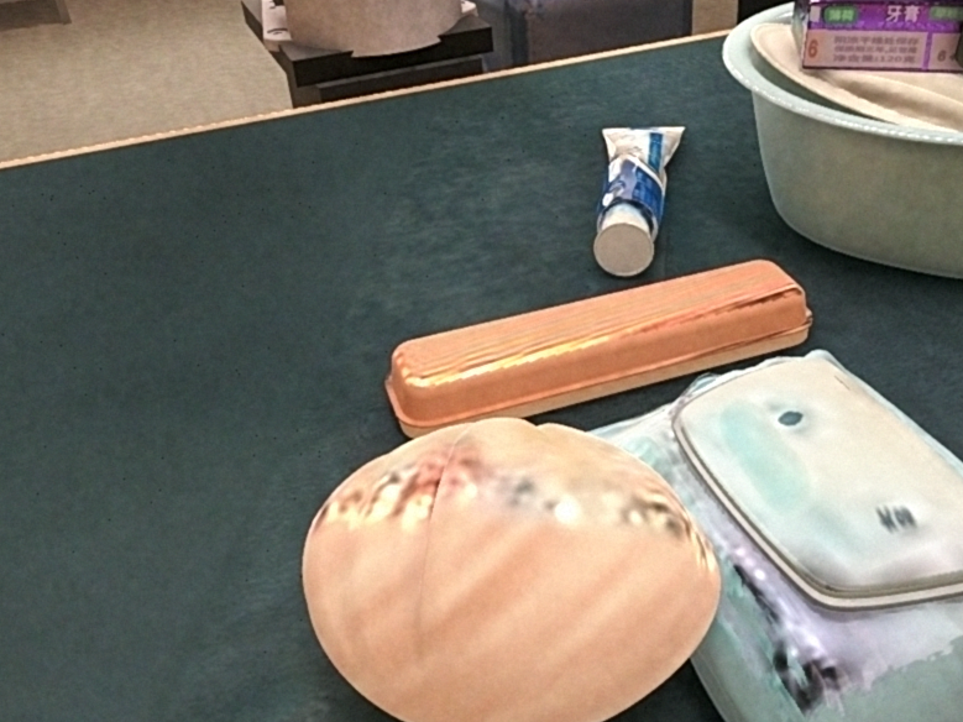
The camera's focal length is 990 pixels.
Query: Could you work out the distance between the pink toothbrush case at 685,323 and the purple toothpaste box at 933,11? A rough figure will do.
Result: The distance is about 8 inches.
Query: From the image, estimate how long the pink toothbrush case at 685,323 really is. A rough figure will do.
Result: I'd guess 8 inches.
